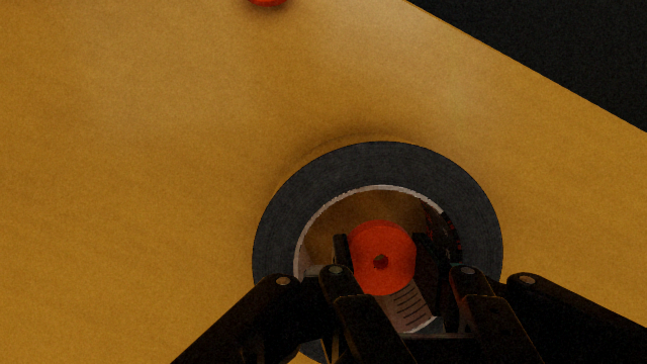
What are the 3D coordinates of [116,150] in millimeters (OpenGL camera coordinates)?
(-118, 18, -194)

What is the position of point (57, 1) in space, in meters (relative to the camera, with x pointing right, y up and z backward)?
(-0.138, 0.094, -0.177)

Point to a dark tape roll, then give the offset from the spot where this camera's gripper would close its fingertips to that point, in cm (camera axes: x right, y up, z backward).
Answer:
(385, 160), offset (0.0, 4.3, 2.2)

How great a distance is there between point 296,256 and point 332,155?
49mm

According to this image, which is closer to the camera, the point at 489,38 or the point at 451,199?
the point at 451,199

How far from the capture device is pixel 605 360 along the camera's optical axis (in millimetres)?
103

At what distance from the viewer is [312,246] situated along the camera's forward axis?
0.209m

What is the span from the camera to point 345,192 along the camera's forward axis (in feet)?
0.493

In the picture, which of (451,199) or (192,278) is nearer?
(451,199)

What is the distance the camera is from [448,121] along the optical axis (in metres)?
0.193

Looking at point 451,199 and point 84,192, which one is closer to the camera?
point 451,199

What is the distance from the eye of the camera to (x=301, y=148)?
19.5cm

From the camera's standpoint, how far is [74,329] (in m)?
0.218

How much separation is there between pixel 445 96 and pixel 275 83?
95mm

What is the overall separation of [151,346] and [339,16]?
23.3cm

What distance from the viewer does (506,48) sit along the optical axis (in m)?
1.182

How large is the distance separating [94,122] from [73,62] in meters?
0.033

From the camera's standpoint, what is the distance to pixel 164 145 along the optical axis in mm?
194
